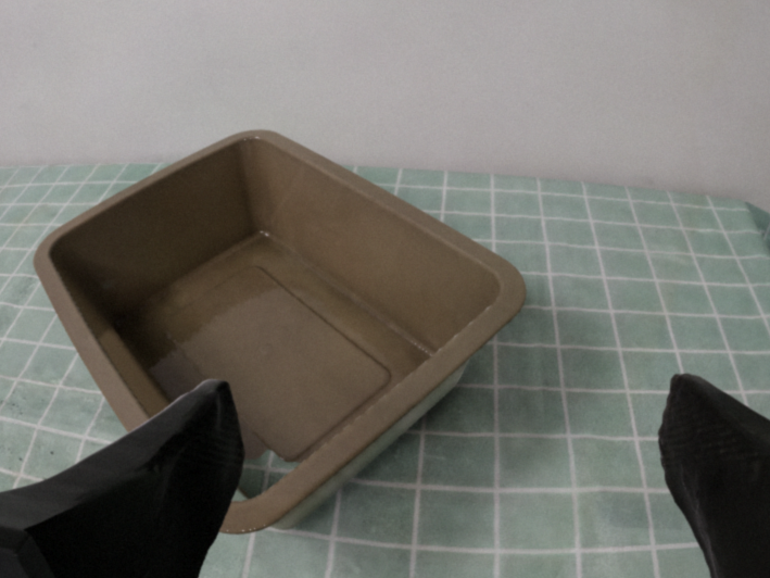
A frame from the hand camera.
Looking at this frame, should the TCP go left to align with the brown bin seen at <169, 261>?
Yes.
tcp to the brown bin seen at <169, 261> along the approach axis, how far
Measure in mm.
Roughly 316 mm.
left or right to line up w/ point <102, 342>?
Left.
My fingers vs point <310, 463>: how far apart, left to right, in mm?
Left by 64 mm.
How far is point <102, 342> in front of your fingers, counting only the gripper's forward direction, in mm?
Roughly 165 mm.
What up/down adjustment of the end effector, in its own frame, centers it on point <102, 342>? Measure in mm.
Down by 68 mm.
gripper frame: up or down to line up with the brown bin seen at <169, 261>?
Down.
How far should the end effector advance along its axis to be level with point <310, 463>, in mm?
Roughly 97 mm.
